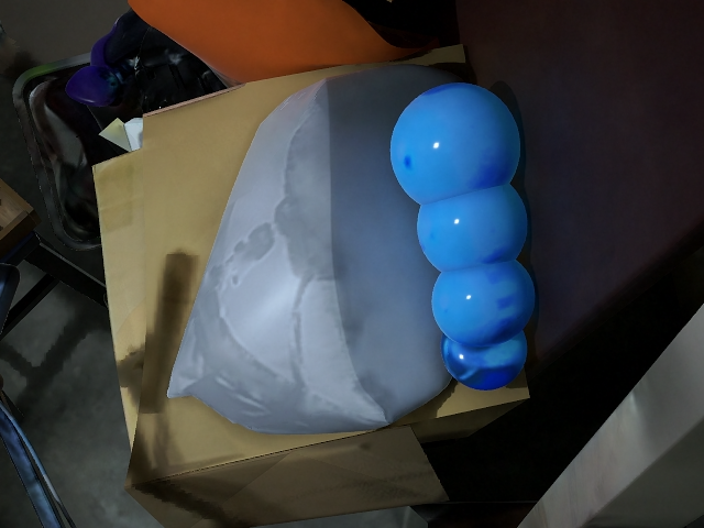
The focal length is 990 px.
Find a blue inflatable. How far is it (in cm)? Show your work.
Position in the image: (479, 234)
Edge pixels: (439, 85), (514, 378)
Size in the image = √((514 - 439)² + (378 - 85)²) = 302 px
True size ≈ 36.3 cm
Distance = focal length × true size / size in the image = 990 × 36.3 / 302 = 119.0 cm
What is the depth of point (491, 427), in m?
2.164
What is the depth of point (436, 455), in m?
2.142
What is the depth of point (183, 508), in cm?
126.5
